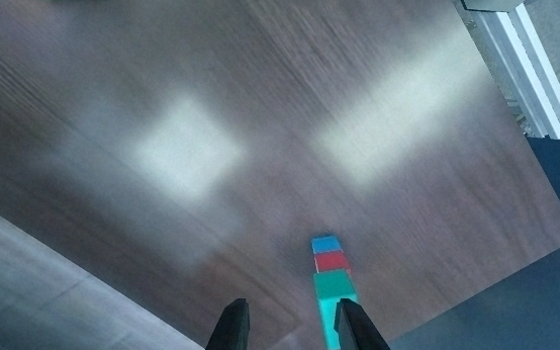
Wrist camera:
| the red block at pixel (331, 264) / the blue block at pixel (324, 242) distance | 1.4 in |
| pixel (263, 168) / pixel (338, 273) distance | 4.8 in |
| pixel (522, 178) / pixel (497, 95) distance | 3.8 in |
